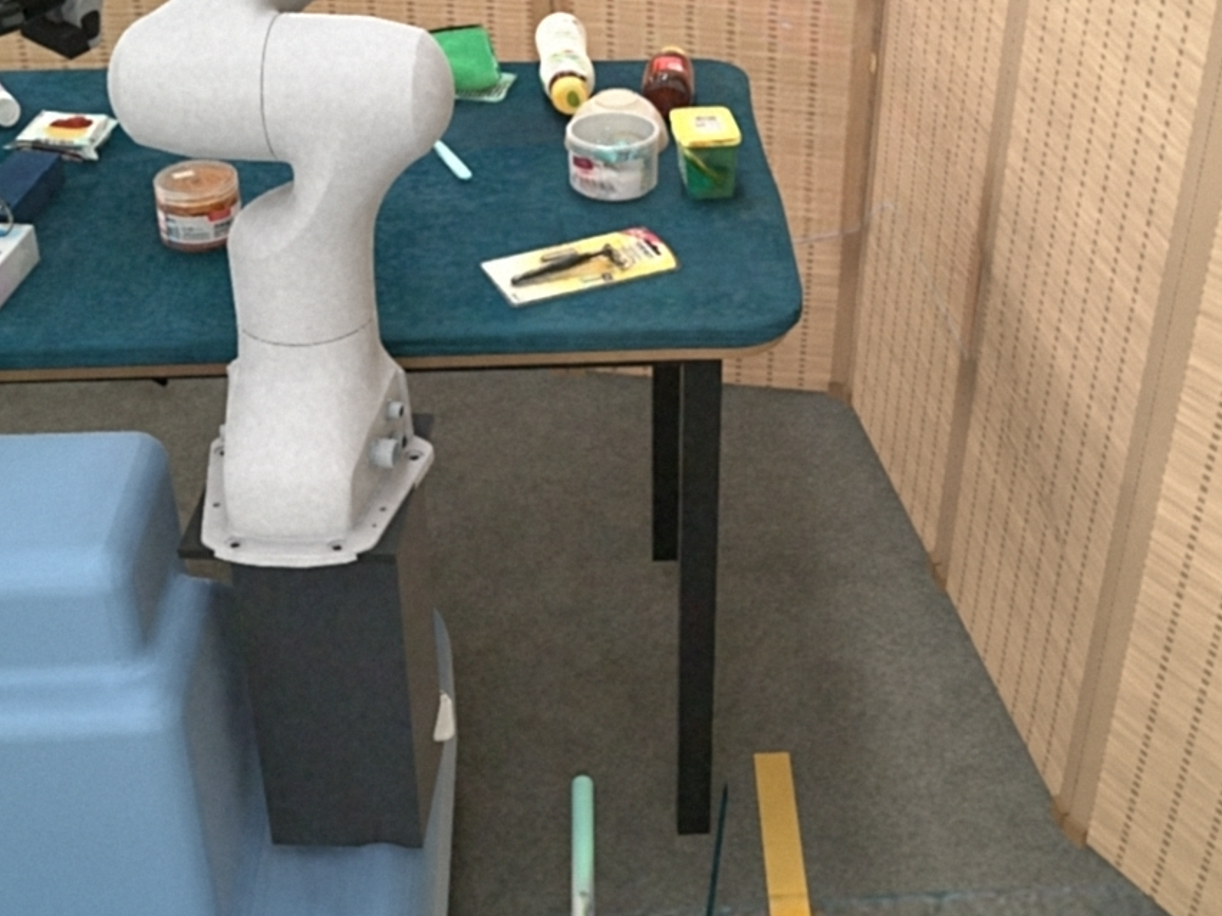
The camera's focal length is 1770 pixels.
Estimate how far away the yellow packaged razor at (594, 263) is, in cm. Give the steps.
Real size ≈ 18.7 cm
Edges: (495, 285), (667, 248)
Size in pixels = √((667 − 495)² + (285 − 248)²) = 176 px
Depth = focal length × real size ÷ size in pixels = 1770 × 18.7 ÷ 176 = 188.1 cm
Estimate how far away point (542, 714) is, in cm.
231.7
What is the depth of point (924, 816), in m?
2.171
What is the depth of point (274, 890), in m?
1.623
